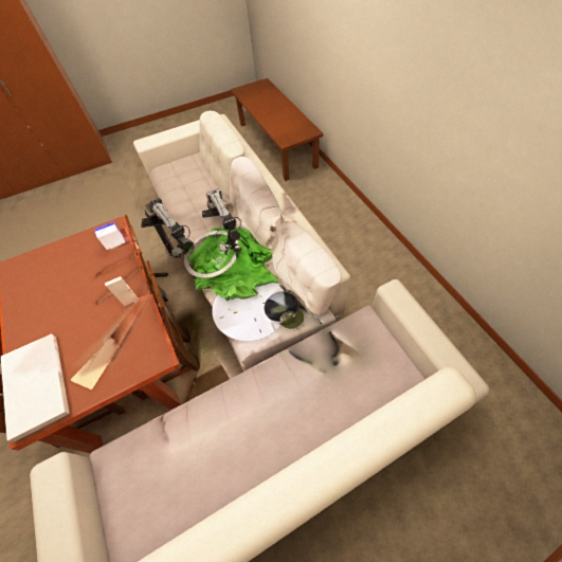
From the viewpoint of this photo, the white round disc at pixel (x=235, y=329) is 2.2 meters away.
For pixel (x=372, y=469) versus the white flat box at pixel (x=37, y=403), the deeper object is the white flat box at pixel (x=37, y=403).
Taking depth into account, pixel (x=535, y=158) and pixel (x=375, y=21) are 1.4 meters apart.
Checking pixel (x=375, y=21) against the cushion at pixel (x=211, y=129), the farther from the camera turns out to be the cushion at pixel (x=211, y=129).
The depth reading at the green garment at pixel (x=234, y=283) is 2.4 meters.
